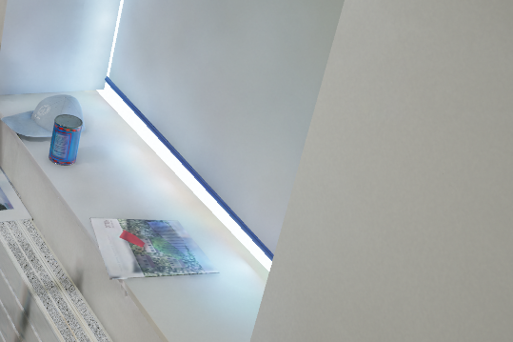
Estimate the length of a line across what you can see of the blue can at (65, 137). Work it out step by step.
Actual size ≈ 13.5 cm
Opposite edges: (61, 165), (69, 114)
Size in pixels = √((69 − 61)² + (165 − 114)²) = 52 px
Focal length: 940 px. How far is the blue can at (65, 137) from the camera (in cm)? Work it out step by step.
Distance = focal length × actual size / size in pixels = 940 × 13.5 / 52 = 244.0 cm
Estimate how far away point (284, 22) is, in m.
2.106
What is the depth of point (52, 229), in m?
2.411
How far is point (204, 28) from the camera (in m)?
2.407
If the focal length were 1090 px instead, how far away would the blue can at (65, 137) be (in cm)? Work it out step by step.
Distance = focal length × actual size / size in pixels = 1090 × 13.5 / 52 = 283.0 cm
